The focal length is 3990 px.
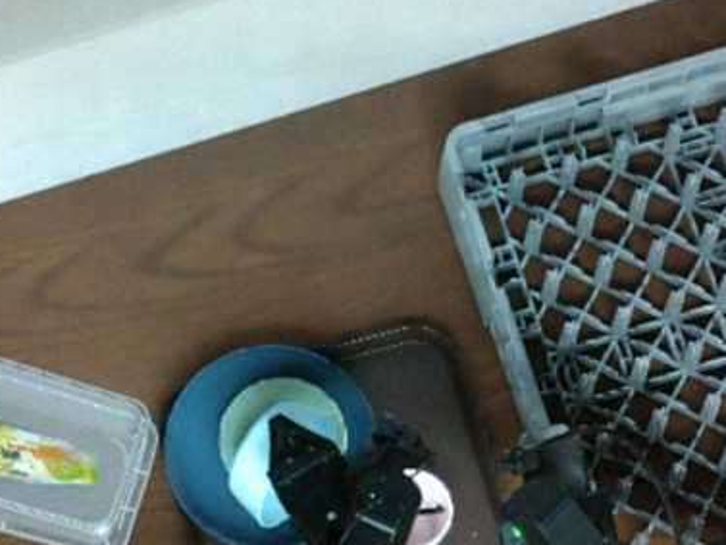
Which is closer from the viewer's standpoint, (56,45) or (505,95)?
(56,45)

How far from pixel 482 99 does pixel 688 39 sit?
213 millimetres

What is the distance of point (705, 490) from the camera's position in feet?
12.430

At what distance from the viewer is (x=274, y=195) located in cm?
387.1

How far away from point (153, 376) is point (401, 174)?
315mm

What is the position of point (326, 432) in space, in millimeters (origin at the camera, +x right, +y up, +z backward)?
(-34, -147, -3667)

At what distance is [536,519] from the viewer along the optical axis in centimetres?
334.0

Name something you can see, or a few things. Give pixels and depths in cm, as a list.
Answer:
- yellow green snack wrapper [6,457]: 376.7 cm

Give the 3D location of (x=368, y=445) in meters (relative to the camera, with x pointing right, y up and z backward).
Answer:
(0.005, -0.154, -3.546)

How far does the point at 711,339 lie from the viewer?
150.12 inches

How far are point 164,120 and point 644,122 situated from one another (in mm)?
473

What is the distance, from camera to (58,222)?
385.8 cm

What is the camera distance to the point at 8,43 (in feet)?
11.571

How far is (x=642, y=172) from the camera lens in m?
3.886

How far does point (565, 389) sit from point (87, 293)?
46.8 centimetres

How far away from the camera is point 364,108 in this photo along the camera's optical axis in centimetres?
390.1

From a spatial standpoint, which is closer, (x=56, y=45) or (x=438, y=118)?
(x=56, y=45)
